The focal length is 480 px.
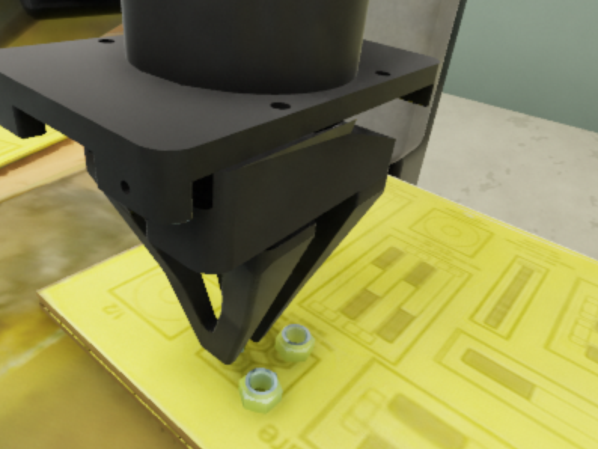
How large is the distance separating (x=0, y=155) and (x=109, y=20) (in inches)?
6.77

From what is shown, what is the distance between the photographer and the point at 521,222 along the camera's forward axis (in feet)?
6.065

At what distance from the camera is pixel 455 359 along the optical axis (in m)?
0.190

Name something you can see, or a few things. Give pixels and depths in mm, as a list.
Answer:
- nut (299, 354): 176 mm

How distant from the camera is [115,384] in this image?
173mm

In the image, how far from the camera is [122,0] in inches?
3.87

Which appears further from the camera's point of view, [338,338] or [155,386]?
[338,338]

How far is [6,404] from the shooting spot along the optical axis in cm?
16.1

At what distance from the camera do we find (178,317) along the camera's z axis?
0.191m

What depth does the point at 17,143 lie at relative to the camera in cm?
30.2

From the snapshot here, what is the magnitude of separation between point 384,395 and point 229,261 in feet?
0.350

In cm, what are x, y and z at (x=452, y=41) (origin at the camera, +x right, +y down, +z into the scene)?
(19.6, -23.3, 60.3)

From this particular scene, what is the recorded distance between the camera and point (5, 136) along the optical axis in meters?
0.310

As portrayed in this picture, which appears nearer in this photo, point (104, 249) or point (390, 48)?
point (390, 48)

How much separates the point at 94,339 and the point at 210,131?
13.0 cm

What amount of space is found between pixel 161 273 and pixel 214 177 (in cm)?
14.5

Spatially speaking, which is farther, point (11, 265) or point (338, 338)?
point (11, 265)

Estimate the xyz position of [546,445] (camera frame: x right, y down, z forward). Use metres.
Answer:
(0.082, 0.073, 0.162)
